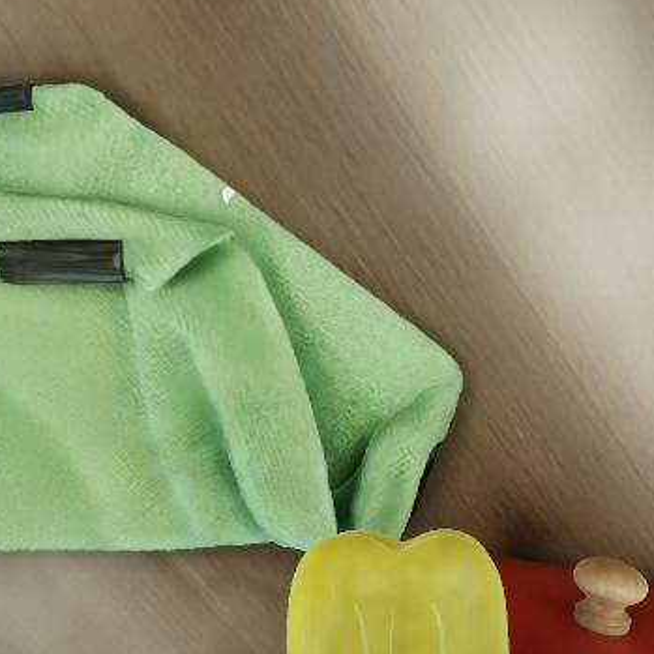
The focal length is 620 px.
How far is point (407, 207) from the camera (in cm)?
22.6
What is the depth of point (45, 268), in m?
0.222
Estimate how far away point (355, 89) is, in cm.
21.8
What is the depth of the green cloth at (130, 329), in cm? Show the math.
Actual size ~ 16.0 cm
Edges: (130, 116), (130, 549)
Size in the image = 549 - 116 = 433 px
Depth = focal length * actual size / size in the image = 620 * 16.0 / 433 = 22.9 cm
